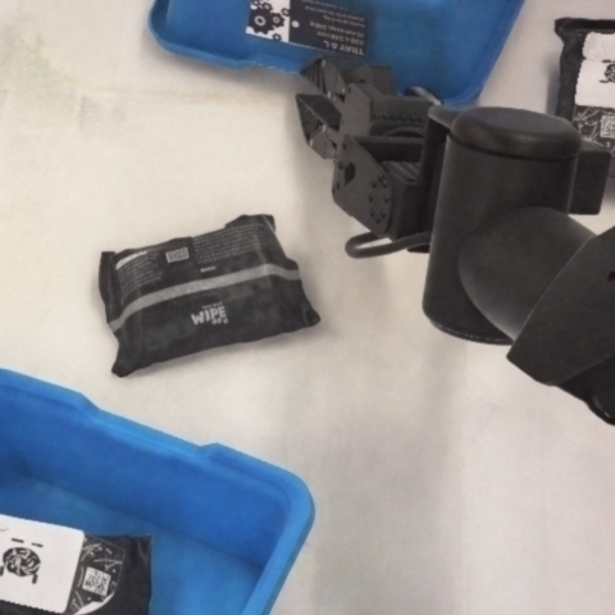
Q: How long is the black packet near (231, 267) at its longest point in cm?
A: 13 centimetres
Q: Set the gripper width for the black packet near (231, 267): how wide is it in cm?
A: 8 centimetres
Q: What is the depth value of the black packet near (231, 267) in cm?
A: 204 centimetres
